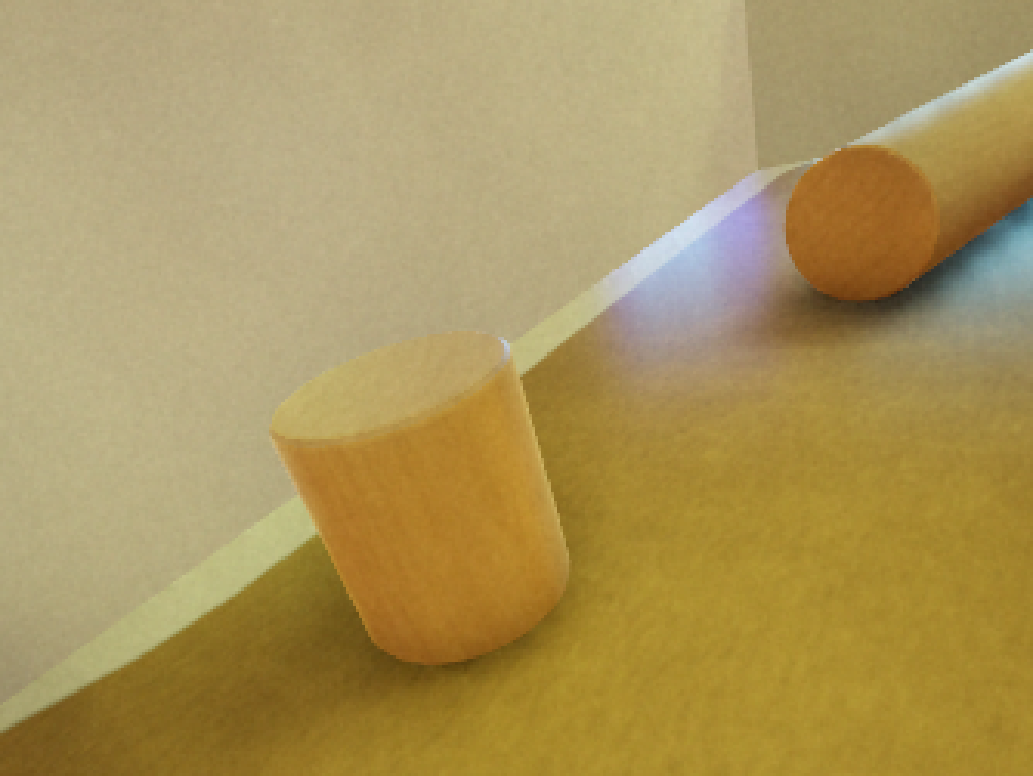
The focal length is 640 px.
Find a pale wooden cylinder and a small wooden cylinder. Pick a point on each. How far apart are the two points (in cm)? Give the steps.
Pale wooden cylinder: at (895, 171), depth ≈ 11.2 cm
Small wooden cylinder: at (412, 514), depth ≈ 6.5 cm
Offset across the image ≈ 9.7 cm
Depth offset = 11.2 − 6.5 = 4.7 cm
Total distance = √(offset across the image² + depth offset²) = √(9.7² + 4.7²) = 10.8 cm
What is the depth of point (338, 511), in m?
0.07
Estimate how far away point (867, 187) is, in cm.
11.7
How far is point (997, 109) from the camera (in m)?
0.12
